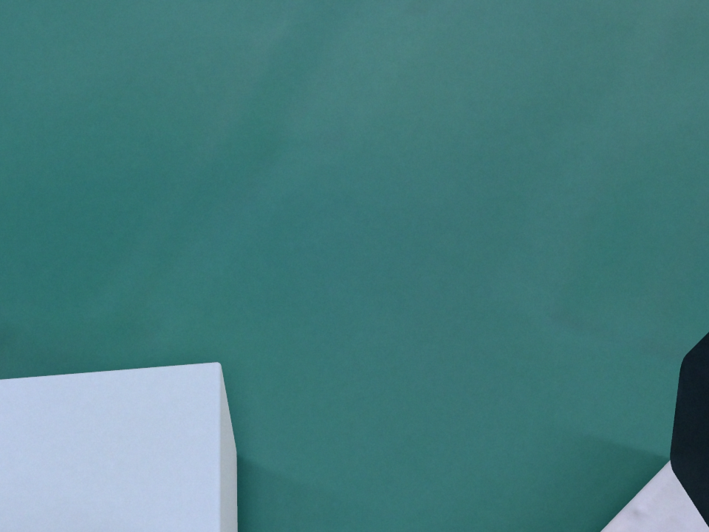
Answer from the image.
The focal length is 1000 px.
In terms of depth, which comes first from the camera: the point at (118,425) or the point at (706,391)?
the point at (706,391)

How long would a straight line from the point at (50,529) to the point at (151,380) be?
1.3 in

Depth to the point at (92,454), please.
6.8 in

In terms of depth, which comes first from the camera: the point at (111,493) or the point at (707,397)?
the point at (707,397)

how far the point at (707,397) from the point at (118,425)
4.5 in

